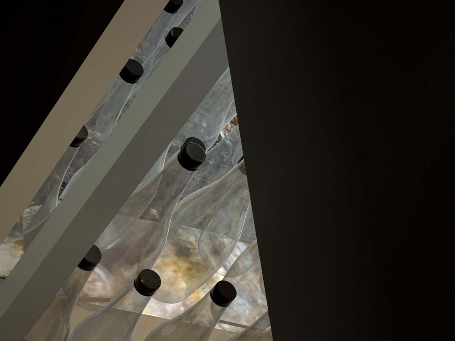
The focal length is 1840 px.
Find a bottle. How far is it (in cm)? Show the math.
Pixel: (211, 310)
Opposite edges: (186, 310), (208, 340)
Size in the image = sqrt((208 - 186)^2 + (340 - 310)^2) = 37 px
Real size: about 4.8 cm
Depth = focal length * real size / size in the image = 1840 * 4.8 / 37 = 238.7 cm
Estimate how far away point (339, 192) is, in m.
0.989
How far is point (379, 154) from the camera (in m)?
0.960
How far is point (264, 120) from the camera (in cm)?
108.5
